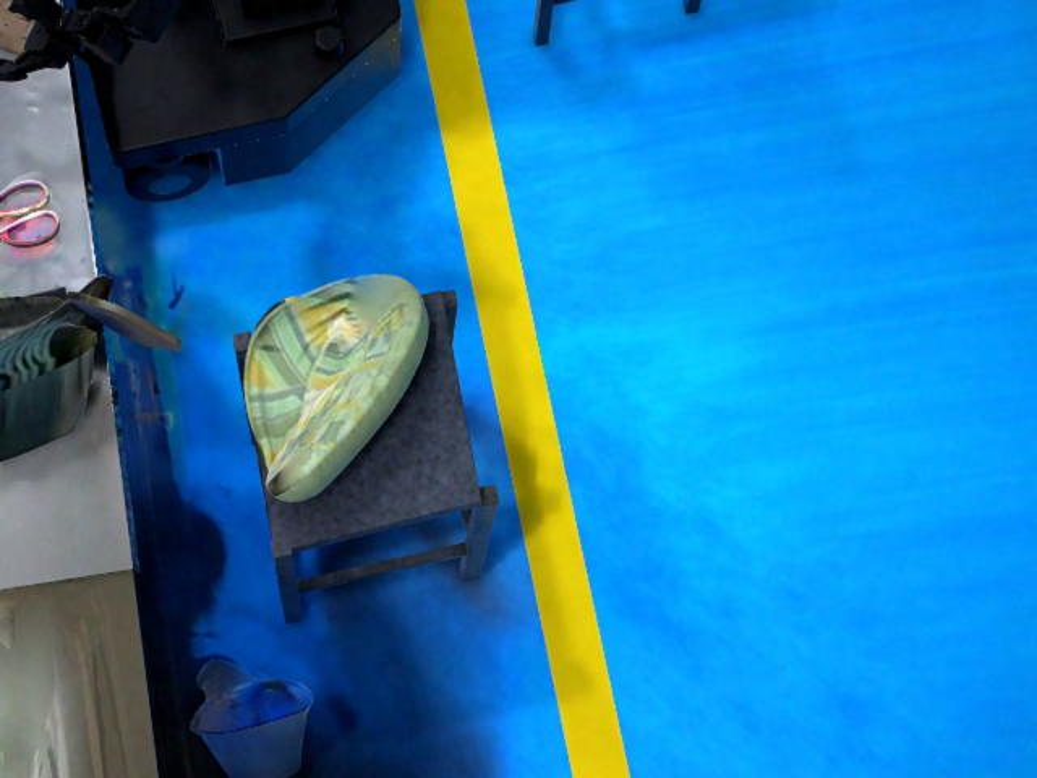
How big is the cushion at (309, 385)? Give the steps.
Physical size ≈ 38.8 cm
Opposite edges: (259, 449), (396, 277)
Size in pixels = sqrt((396 - 259)^2 + (449 - 277)^2) = 220 px
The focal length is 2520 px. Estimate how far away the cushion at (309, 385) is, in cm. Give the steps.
Distance = focal length * physical size / size in pixels = 2520 * 38.8 / 220 = 444.4 cm
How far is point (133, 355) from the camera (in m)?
4.857
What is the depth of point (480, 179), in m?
5.023
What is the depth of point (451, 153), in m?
5.039
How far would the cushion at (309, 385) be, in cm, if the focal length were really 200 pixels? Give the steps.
Distance = focal length * physical size / size in pixels = 200 * 38.8 / 220 = 35.3 cm
